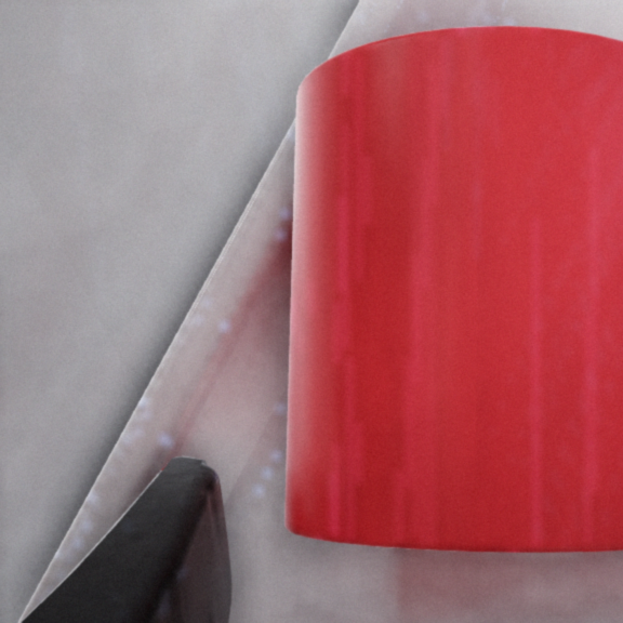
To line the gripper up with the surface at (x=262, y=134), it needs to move 2.7 cm left.
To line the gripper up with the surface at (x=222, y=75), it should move 3.3 cm left and 4.0 cm up.
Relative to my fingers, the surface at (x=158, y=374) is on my left.
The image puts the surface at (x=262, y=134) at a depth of 14.3 cm.
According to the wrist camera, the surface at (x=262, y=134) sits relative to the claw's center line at 3.3 cm up.
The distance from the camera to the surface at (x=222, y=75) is 14.4 cm.
